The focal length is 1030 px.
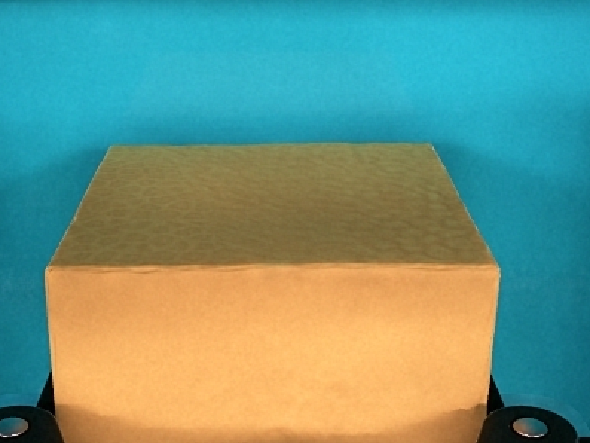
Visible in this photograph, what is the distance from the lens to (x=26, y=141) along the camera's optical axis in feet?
0.648

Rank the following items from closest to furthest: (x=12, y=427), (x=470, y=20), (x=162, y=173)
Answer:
(x=12, y=427)
(x=162, y=173)
(x=470, y=20)

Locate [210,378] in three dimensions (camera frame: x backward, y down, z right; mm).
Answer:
(-139, 21, -12)

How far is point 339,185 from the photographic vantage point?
16.6 cm

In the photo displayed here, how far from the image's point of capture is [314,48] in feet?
0.631

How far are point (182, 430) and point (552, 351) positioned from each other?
10.2 centimetres

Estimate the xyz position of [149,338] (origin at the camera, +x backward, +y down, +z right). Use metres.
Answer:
(-0.137, 0.016, -0.020)

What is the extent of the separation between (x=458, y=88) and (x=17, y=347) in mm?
105

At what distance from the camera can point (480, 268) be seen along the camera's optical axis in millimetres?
135

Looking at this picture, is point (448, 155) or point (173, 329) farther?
point (448, 155)

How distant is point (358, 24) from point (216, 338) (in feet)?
0.257

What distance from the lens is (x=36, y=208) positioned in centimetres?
20.3

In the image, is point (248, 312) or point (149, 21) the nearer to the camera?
point (248, 312)

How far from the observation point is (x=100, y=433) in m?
0.142

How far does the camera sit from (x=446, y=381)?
14.0 centimetres

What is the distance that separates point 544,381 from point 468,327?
89mm

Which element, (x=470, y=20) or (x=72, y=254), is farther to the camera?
(x=470, y=20)

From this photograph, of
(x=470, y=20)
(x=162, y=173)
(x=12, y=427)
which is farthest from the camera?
(x=470, y=20)

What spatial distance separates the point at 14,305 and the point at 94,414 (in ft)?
0.249

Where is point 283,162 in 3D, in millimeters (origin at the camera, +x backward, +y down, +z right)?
(-176, -10, -2)

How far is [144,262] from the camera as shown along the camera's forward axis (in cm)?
13.5

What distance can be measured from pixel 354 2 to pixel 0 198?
7.9 cm

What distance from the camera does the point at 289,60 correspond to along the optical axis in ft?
0.634
